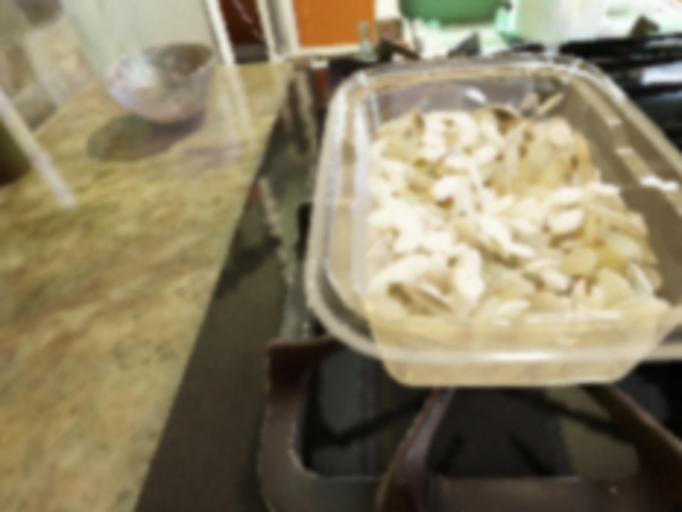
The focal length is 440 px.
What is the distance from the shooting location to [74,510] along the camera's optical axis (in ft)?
0.775

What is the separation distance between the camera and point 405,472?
0.170 m

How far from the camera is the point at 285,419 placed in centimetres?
21.9

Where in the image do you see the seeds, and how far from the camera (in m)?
[610, 256], 0.169 m

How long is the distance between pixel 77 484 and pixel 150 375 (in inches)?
2.33

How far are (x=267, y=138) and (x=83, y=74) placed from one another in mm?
346

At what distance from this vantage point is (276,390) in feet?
0.734

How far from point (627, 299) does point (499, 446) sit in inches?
4.19

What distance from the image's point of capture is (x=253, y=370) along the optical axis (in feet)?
0.884

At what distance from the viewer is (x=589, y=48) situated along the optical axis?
0.401 metres

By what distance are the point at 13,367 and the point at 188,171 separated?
0.208 metres

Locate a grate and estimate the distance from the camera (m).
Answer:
(657,504), 0.173 m

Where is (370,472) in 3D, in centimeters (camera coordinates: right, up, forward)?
(1.5, -9.9, 22.6)

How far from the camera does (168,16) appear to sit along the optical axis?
32.92 inches

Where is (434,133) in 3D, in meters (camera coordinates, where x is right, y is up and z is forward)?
(0.052, 0.071, 0.233)

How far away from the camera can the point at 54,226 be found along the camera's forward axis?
1.274ft
